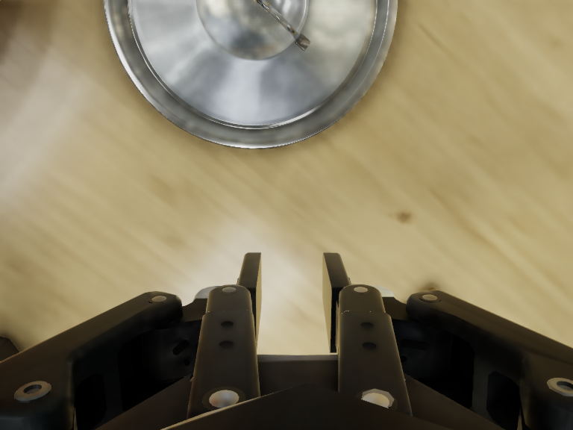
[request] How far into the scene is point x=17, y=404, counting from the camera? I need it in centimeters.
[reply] 8.3
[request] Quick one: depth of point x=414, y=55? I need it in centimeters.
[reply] 21.0
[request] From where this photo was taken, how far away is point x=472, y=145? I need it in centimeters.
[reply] 22.2
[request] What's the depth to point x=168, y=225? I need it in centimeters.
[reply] 22.1
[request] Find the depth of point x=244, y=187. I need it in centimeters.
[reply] 21.9
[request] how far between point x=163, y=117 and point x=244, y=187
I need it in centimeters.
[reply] 4.7
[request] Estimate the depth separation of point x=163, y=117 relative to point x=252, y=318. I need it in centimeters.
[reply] 10.0
